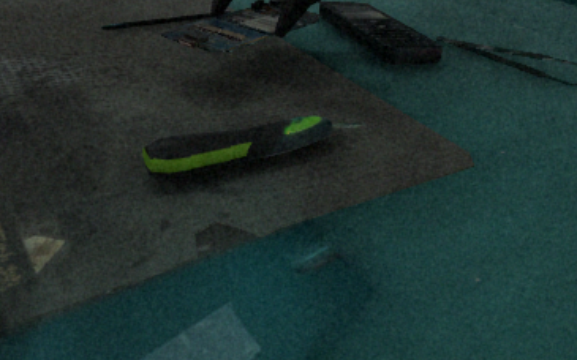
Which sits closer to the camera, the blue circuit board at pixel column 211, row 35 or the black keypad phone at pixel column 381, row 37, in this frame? The blue circuit board.
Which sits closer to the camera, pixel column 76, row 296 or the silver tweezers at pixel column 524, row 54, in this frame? Pixel column 76, row 296.
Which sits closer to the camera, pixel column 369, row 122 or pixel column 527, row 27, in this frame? Pixel column 369, row 122.
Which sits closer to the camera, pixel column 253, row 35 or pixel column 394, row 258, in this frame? Pixel column 394, row 258.
